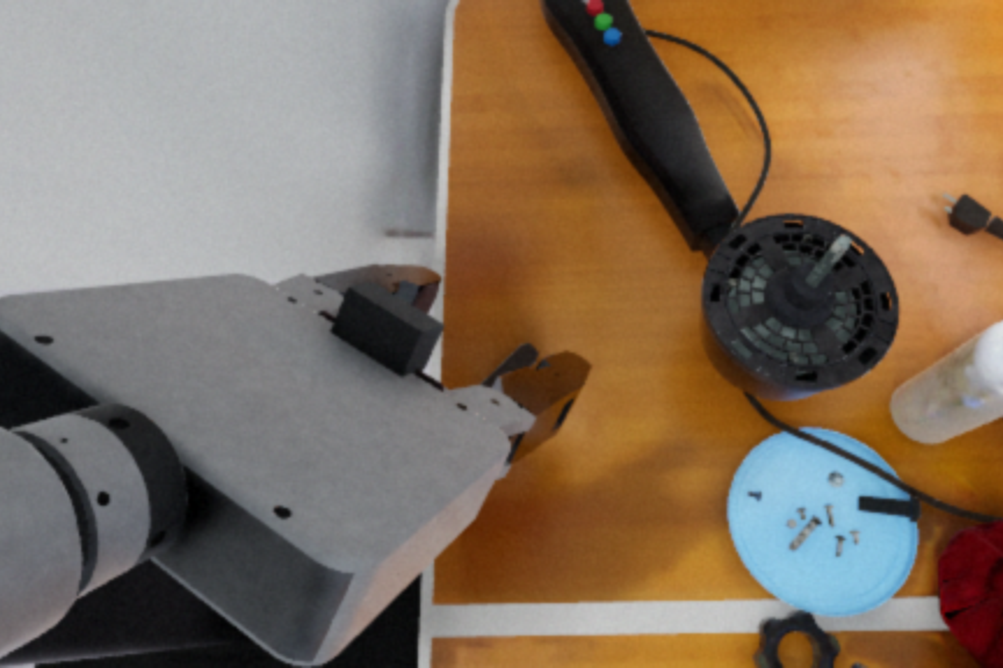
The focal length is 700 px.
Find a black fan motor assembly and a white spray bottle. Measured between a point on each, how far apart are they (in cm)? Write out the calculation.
Black fan motor assembly: pixel (820, 337), depth ≈ 45.6 cm
White spray bottle: pixel (960, 388), depth ≈ 43.6 cm
Difference in the image plane ≈ 8.4 cm
Depth difference = 45.6 − 43.6 = 2.0 cm
Distance = √(difference in the image plane² + depth difference²) = √(8.4² + 2.0²) = 8.6 cm
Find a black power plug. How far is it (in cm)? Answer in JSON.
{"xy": [969, 219], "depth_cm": 56.5}
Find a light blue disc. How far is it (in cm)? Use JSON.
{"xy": [850, 583], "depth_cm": 48.1}
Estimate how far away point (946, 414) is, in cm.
46.1
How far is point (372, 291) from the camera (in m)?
0.314
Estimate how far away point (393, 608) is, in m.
0.900
